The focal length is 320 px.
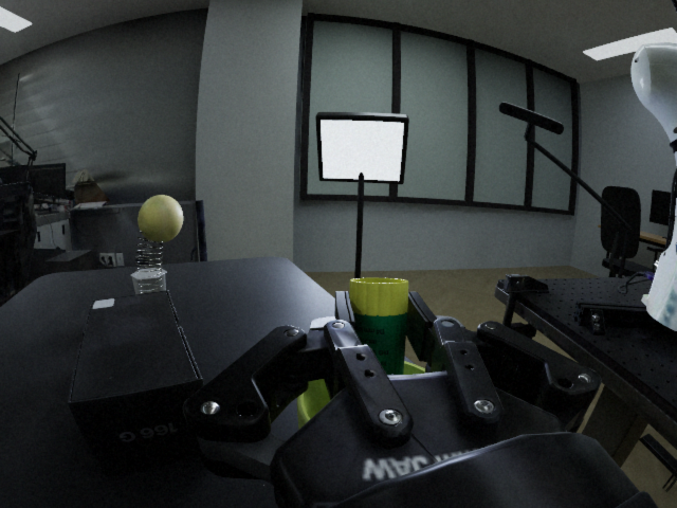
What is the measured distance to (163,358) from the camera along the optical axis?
0.691ft

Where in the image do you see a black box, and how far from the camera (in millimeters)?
(147,357), 208 millimeters

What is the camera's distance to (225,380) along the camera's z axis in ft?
0.283

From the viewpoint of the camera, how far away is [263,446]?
7.2cm

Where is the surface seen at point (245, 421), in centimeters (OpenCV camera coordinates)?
(-2.3, 4.3, 7.1)

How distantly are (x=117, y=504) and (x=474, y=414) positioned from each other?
0.792 ft

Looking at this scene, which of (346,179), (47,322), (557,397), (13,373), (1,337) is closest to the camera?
(557,397)

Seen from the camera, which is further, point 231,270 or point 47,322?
point 231,270

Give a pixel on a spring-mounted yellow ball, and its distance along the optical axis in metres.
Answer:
(154,221), 0.401 metres

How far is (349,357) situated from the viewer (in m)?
0.095

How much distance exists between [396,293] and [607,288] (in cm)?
68.0

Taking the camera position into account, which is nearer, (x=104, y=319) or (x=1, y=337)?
(x=104, y=319)

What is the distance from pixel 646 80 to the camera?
0.227 m

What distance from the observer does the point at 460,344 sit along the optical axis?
3.99 inches

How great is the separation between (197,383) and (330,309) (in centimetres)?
33.1

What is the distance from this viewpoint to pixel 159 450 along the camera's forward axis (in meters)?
0.180

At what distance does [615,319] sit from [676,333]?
14.0cm

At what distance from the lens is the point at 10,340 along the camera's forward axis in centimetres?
28.3

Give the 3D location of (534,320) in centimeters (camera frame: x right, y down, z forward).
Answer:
(32.1, 10.8, 44.7)
